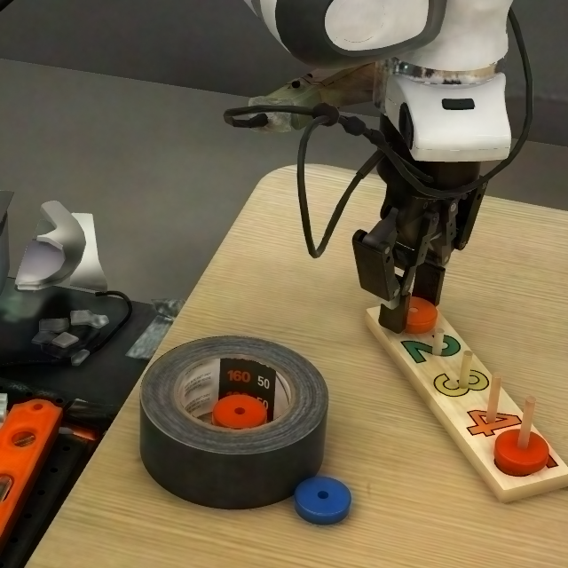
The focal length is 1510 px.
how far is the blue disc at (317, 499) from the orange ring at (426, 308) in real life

Between the orange ring at (426, 308) and the blue disc at (317, 499), the distance is 21.8 cm.

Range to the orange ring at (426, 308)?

The distance from the camera to the orange ring at (426, 308) is 114.7 cm.

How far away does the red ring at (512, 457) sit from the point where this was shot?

The distance between the lens and the red ring at (512, 457) is 101.4 cm.

